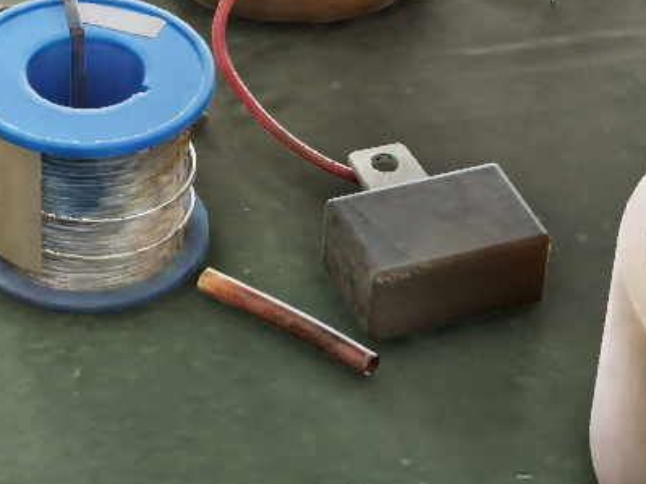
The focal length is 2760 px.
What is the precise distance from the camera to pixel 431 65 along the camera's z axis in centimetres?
59.1

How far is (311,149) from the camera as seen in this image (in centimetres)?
55.0

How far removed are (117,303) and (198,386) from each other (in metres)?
0.025

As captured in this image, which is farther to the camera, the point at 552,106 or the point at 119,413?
the point at 552,106

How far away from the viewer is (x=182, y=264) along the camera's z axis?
20.92 inches

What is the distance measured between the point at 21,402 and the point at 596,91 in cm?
15.3

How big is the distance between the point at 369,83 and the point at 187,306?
8.2 centimetres

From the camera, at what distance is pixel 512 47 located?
0.597 m

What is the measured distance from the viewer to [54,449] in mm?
496

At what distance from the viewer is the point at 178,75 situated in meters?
0.516

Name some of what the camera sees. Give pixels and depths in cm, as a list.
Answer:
- dark capacitor (483, 238): 52.0 cm
- blue solder spool (49, 172): 50.6 cm

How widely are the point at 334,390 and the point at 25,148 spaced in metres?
0.073

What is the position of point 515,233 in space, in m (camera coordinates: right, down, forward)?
(0.036, -0.002, 0.522)

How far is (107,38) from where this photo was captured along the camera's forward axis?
524 millimetres

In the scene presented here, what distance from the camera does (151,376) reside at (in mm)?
512

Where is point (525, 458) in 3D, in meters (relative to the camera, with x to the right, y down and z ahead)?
(0.037, 0.039, 0.501)
